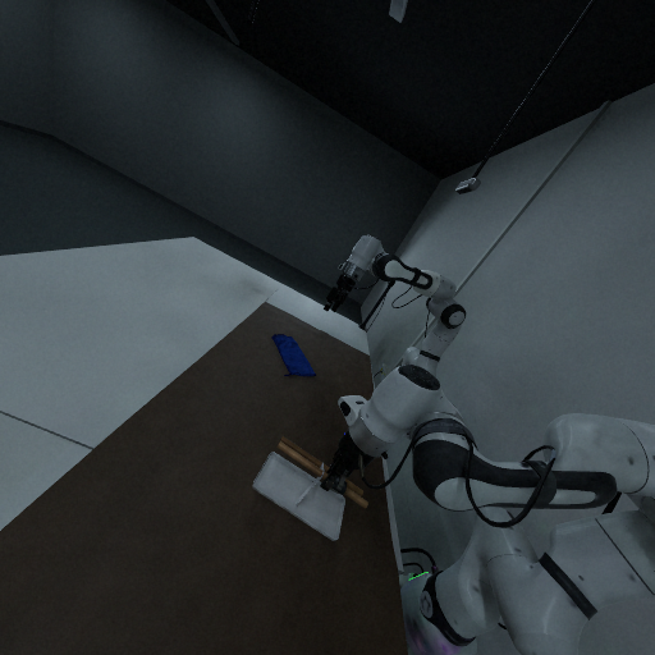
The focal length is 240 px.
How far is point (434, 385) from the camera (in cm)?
39.1
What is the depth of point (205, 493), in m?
0.568
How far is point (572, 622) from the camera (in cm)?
41.5
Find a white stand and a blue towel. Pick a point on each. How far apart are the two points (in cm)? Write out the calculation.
White stand: pixel (288, 480), depth ≈ 63.1 cm
Blue towel: pixel (289, 348), depth ≈ 124.2 cm
Gap in the image plane ≈ 30.8 cm
Depth gap = 124.2 − 63.1 = 61.1 cm
Distance = √(gap in the image plane² + depth gap²) = √(30.8² + 61.1²) = 68.4 cm
